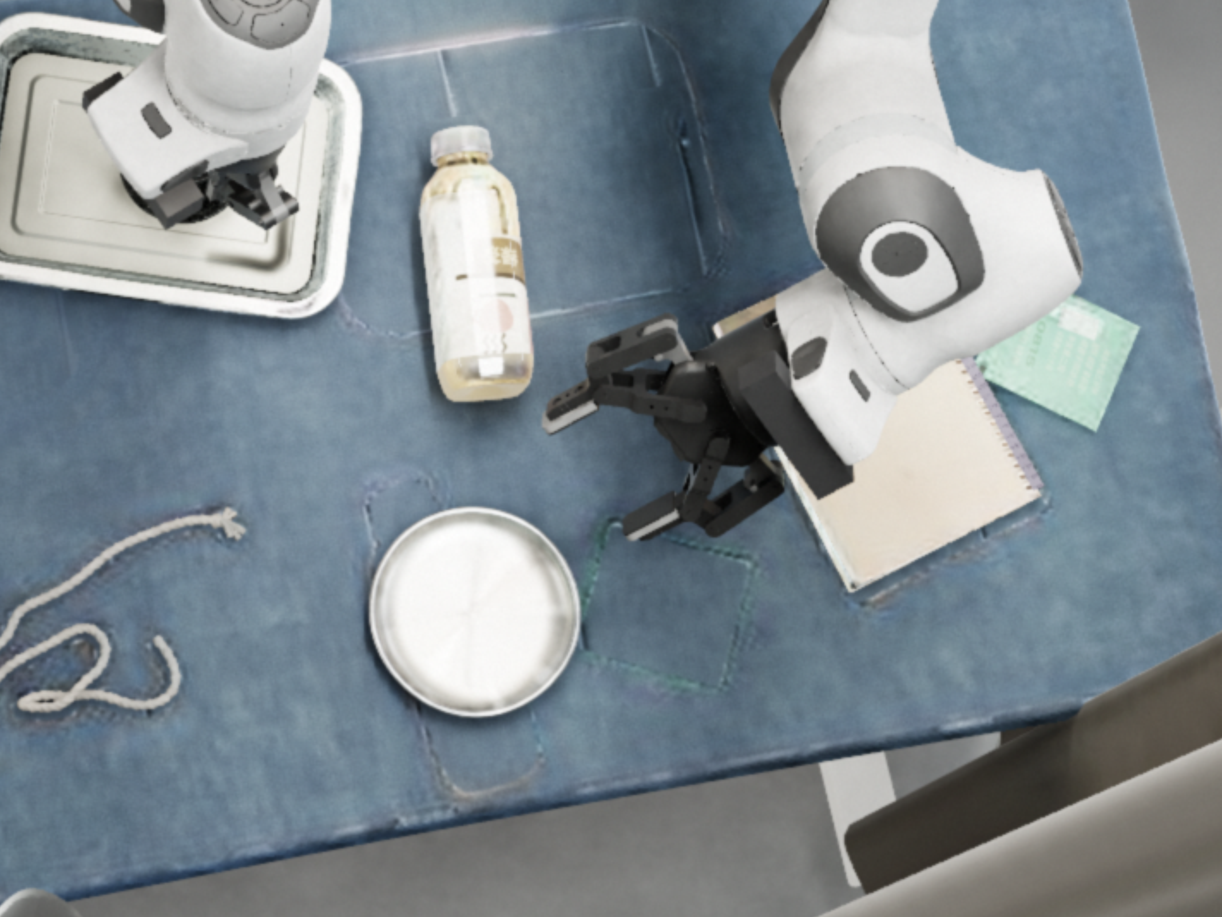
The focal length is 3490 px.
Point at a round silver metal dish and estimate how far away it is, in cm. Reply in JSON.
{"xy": [460, 639], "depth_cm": 225.9}
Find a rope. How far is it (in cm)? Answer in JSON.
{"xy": [64, 698], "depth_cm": 219.5}
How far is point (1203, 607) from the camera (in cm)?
235.3
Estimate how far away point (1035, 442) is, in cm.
236.0
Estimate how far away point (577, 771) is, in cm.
225.3
